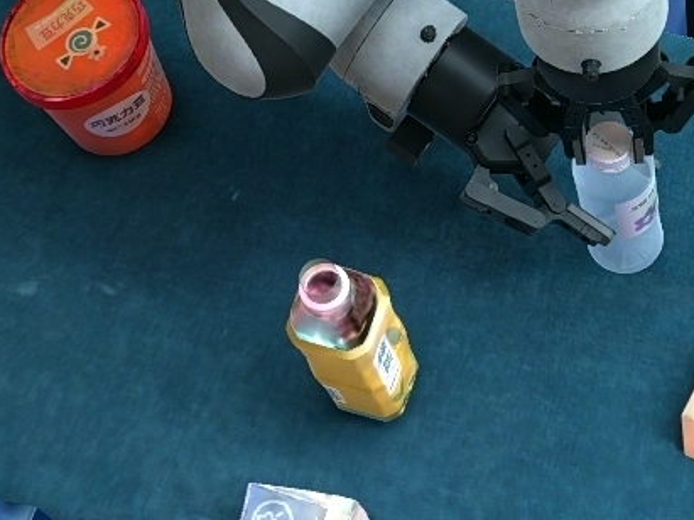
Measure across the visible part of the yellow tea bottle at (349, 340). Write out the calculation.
True size ≈ 6.8 cm
Edges: (307, 362), (396, 317)
Size in the image = √((396 − 307)² + (362 − 317)²) = 100 px
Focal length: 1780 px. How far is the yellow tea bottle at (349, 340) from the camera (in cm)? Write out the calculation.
Distance = focal length × true size ÷ size in the image = 1780 × 6.8 ÷ 100 = 121.0 cm
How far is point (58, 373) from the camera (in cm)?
134.6
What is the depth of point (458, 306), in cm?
132.6
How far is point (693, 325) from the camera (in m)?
1.29
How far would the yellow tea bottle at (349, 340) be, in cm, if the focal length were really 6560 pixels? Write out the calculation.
Distance = focal length × true size ÷ size in the image = 6560 × 6.8 ÷ 100 = 446.1 cm
